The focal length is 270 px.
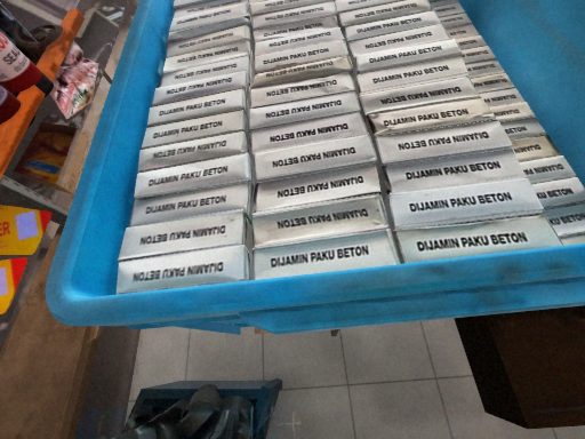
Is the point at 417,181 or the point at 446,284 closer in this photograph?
the point at 446,284

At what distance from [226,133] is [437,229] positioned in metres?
0.178

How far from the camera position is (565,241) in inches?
8.70

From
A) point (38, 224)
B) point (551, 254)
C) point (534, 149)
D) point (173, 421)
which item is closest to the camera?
point (551, 254)

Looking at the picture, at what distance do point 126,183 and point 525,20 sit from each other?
437 millimetres

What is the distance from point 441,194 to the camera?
0.593 feet

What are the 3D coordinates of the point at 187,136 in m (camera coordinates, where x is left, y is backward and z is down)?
(0.091, -0.230, -0.072)

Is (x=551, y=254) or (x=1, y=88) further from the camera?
(x=1, y=88)

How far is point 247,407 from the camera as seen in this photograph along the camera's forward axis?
0.727 meters

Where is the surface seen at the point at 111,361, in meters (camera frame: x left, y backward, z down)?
(0.704, -1.034, 0.553)

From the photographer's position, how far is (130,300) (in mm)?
140

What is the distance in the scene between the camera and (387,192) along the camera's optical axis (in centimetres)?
18.8

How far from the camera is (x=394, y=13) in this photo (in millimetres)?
276

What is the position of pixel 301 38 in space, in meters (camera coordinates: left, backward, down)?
(-0.009, -0.275, -0.187)

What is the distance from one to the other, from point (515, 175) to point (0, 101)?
3.478 feet

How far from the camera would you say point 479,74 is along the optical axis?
314 mm

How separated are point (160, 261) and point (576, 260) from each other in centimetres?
22.9

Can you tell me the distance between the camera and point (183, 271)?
0.176 metres

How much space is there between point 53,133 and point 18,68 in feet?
0.637

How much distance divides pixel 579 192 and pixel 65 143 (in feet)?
3.817

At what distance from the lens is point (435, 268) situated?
0.129m

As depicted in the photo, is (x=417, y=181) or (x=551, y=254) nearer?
(x=551, y=254)

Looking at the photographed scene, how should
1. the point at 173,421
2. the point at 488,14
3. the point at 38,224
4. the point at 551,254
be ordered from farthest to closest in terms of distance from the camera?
the point at 173,421 > the point at 38,224 > the point at 488,14 > the point at 551,254
